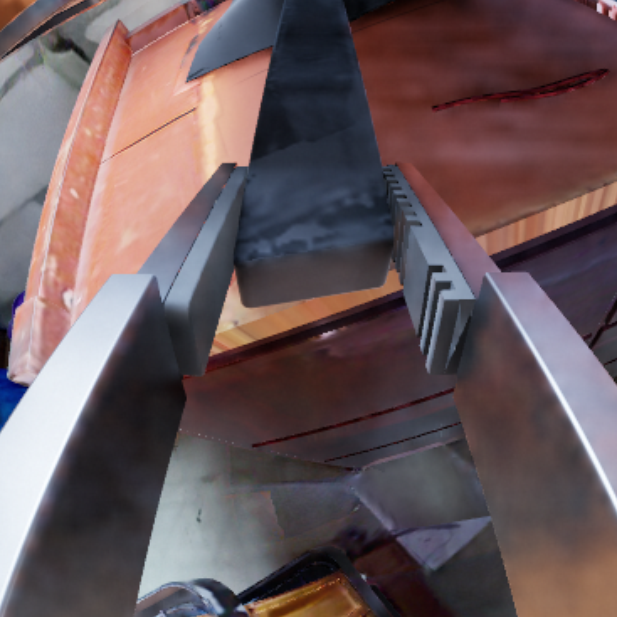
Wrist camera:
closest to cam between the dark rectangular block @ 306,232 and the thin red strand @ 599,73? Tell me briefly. The dark rectangular block, I think.
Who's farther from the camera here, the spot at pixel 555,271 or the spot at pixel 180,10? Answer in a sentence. The spot at pixel 180,10 is farther.
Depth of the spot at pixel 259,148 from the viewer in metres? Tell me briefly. Roughly 0.09 m from the viewpoint.
